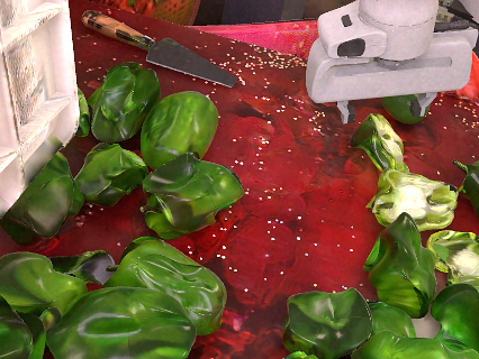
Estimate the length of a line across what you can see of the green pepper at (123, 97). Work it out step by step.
True size ≈ 10.3 cm
Opposite edges: (98, 139), (142, 68)
Apparent size = sqrt((142 - 98)^2 + (139 - 68)^2) = 84 px
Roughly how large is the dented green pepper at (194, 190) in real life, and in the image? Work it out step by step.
True size ≈ 11.1 cm
Opposite edges: (145, 215), (233, 171)
Apparent size = sqrt((233 - 145)^2 + (215 - 171)^2) = 98 px
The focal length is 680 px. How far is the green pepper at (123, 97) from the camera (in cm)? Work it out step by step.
Distance from the camera = focal length * true size / apparent size = 680 * 10.3 / 84 = 83.4 cm
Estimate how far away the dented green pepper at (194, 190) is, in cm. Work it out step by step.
Distance from the camera = focal length * true size / apparent size = 680 * 11.1 / 98 = 77.0 cm
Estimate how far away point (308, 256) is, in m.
0.78
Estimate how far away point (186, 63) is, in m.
1.00
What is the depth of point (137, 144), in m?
0.86
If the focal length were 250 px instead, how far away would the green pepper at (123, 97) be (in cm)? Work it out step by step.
Distance from the camera = focal length * true size / apparent size = 250 * 10.3 / 84 = 30.7 cm
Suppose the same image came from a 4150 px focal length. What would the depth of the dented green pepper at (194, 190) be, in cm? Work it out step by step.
Distance from the camera = focal length * true size / apparent size = 4150 * 11.1 / 98 = 470.1 cm
